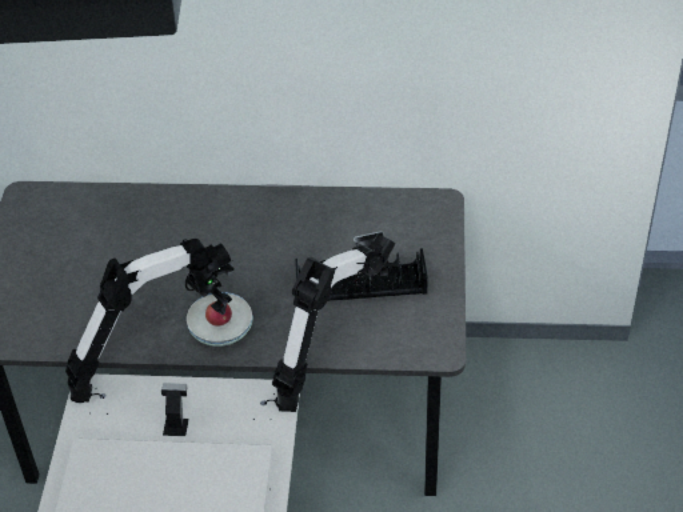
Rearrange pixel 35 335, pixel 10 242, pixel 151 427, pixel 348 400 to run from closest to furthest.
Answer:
pixel 151 427 → pixel 35 335 → pixel 10 242 → pixel 348 400

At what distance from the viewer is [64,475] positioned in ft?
11.774

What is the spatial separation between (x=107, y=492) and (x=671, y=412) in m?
2.100

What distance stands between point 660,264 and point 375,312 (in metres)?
1.587

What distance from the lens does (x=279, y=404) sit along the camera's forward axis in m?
3.751

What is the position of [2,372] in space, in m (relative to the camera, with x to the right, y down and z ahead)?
(-1.055, 0.363, 4.104)

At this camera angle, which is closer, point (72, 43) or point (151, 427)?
point (151, 427)

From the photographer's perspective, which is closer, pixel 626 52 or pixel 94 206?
pixel 626 52

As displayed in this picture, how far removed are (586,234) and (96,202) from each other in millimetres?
1654

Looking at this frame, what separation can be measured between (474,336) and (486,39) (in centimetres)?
135.4

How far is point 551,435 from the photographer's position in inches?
180.70

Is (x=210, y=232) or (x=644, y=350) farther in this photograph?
(x=644, y=350)

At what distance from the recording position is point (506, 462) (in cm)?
451.8

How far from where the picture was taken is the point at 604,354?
15.867ft

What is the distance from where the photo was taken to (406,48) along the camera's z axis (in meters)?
3.983

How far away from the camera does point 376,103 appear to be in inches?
163.06

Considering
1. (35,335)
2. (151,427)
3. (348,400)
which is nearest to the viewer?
(151,427)

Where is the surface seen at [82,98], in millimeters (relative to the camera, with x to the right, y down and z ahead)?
(-824, -502, 4194)

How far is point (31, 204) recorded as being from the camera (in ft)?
14.387

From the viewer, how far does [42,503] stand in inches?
140.43

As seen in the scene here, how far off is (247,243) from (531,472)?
1.250m

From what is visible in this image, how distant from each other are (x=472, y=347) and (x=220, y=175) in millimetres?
1175

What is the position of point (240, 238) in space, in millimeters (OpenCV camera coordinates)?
(-324, -58, 4248)
